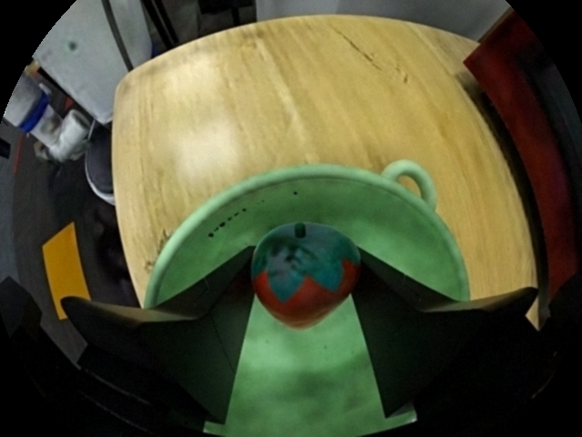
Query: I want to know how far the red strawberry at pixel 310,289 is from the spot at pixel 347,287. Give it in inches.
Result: 0.6 in
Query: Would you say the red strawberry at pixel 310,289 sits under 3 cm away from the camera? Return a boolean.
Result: false
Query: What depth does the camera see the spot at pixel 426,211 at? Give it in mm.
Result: 75 mm
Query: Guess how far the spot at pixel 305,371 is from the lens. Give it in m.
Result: 0.115 m
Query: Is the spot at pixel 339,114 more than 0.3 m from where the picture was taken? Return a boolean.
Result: false
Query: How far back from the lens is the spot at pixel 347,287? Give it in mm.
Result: 70 mm
